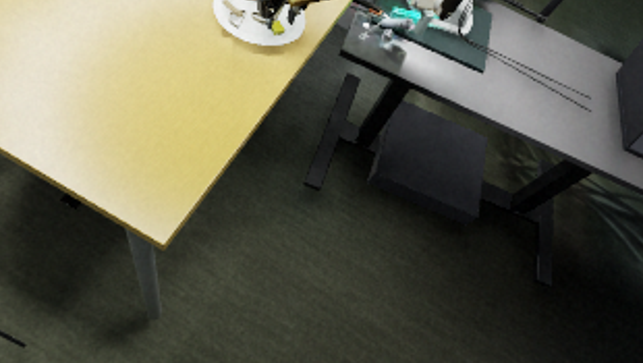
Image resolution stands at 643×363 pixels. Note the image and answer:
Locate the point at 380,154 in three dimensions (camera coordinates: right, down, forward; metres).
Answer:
(0.247, -0.116, 1.868)

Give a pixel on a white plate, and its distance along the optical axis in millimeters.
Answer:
(256, 30), 1076 millimeters

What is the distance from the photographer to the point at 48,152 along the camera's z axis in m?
0.81

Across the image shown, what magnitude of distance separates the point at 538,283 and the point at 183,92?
5.524 ft

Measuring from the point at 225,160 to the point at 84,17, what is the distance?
45.0cm

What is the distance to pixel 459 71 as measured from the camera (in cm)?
134.1

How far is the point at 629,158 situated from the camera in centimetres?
137.5

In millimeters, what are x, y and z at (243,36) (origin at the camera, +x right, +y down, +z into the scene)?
(-180, -339, 1034)

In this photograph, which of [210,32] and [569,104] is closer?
[210,32]

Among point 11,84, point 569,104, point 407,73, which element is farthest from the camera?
point 569,104

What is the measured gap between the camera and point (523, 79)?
140.8 centimetres

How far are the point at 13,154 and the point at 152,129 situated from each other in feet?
0.76

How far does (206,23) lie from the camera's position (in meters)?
1.05

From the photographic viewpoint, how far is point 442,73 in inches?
51.81

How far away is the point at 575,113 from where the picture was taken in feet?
4.61

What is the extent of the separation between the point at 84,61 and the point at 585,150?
135.5cm

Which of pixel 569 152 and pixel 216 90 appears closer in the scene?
pixel 216 90

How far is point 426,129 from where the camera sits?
199.7 cm
